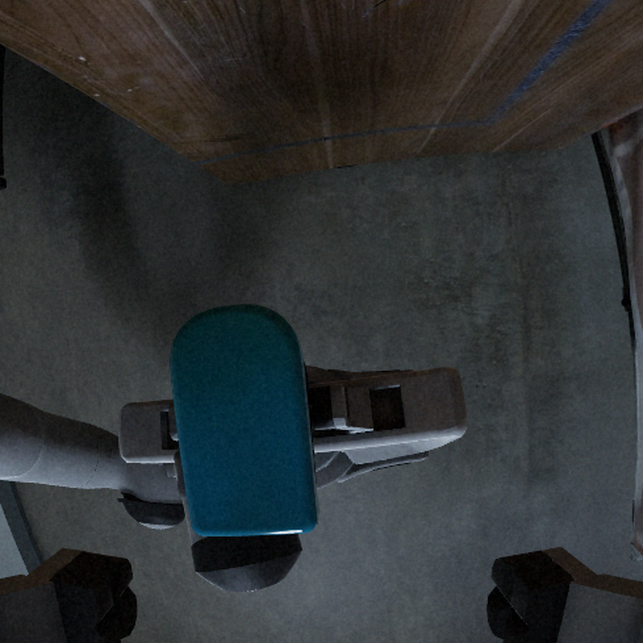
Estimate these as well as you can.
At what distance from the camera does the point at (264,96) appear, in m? The point at (264,96) sits about 0.473 m away.
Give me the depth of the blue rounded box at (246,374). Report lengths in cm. It's roughly 16.8 cm from the lens.
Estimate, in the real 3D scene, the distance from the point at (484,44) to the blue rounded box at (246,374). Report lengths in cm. It comes to 41.1 cm.
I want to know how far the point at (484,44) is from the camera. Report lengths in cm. The camera is 38.0 cm from the point at (484,44).
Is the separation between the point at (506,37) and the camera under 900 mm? Yes.
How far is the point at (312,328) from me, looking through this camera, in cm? About 95.0 cm.
